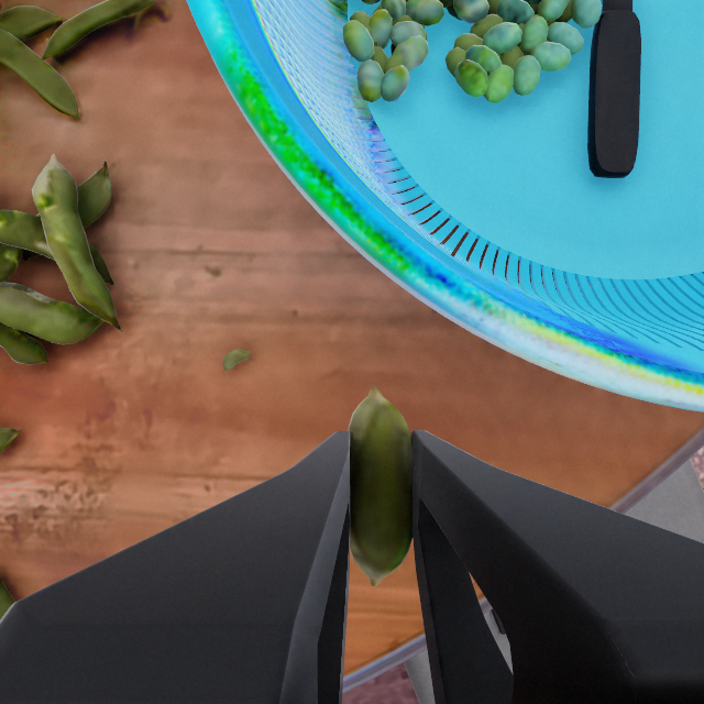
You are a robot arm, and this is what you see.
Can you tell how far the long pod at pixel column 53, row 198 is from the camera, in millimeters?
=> about 181 mm
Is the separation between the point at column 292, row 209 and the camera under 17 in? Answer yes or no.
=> yes
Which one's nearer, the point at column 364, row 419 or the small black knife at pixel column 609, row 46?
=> the point at column 364, row 419
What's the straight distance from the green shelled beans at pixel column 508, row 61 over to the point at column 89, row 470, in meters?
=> about 0.213 m
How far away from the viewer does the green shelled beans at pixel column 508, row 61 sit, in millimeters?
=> about 195 mm
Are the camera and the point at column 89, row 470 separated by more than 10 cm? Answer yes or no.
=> yes
